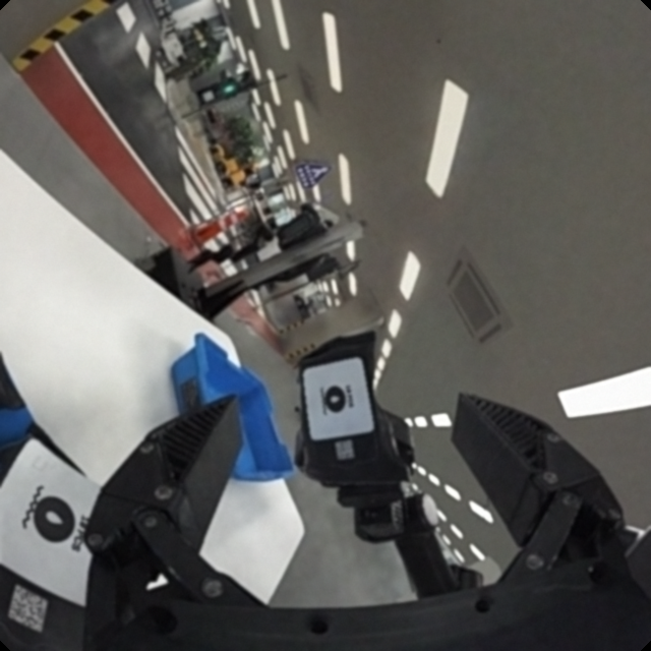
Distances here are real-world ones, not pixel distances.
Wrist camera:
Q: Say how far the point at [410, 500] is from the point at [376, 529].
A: Around 114 mm
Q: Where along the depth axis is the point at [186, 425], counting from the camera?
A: Around 104 mm
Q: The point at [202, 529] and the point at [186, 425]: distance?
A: Around 40 mm
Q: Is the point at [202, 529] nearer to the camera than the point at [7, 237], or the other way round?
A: The point at [202, 529]
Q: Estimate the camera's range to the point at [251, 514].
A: Around 492 mm
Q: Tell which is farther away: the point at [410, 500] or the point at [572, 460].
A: The point at [410, 500]
